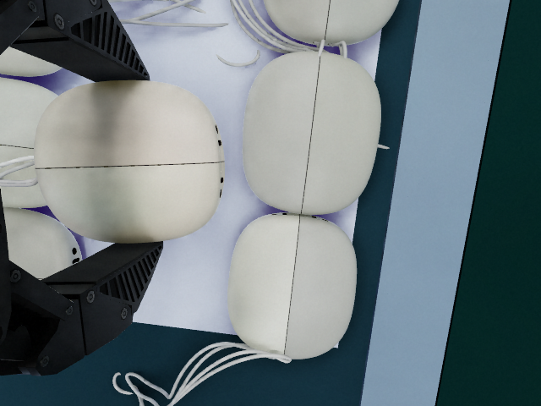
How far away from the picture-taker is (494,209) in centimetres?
22.4

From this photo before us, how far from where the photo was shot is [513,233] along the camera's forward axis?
0.740 feet

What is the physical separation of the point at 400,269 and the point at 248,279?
4.28 inches

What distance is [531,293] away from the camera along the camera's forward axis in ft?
0.755

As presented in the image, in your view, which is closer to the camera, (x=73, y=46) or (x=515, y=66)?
(x=73, y=46)

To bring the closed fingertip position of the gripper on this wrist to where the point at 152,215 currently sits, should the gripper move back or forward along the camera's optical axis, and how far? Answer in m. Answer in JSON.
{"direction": "back", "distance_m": 0.030}

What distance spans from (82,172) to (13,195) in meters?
0.094

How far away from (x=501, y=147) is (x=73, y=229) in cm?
27.3

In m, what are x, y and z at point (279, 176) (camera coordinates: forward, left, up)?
(0.205, -0.006, 0.017)

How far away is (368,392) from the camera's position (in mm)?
246

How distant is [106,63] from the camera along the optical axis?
14.5 cm

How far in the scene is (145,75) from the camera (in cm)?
17.6

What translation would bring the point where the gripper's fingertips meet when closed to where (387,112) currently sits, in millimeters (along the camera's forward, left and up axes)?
(22, -157, 38)

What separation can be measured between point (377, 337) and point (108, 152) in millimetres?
216

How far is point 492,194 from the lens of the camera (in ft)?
0.732

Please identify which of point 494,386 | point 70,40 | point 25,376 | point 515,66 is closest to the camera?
point 70,40

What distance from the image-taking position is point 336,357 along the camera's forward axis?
0.248 metres

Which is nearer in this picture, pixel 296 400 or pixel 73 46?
pixel 73 46

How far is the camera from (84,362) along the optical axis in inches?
10.29

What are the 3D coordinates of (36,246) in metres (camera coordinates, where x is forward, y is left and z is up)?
(0.222, 0.159, -0.030)

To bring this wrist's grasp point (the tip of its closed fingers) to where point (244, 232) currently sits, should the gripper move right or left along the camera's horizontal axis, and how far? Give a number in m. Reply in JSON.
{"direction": "right", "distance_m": 0.060}

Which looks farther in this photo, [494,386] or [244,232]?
[494,386]

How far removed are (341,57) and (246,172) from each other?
93 mm

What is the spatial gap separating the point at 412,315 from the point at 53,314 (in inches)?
8.73

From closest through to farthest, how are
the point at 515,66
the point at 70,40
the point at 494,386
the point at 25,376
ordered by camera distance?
the point at 70,40 → the point at 515,66 → the point at 494,386 → the point at 25,376

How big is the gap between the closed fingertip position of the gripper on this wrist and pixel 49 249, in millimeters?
95

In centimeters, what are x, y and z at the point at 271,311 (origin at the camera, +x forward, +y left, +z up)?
(21.7, -0.1, -7.2)
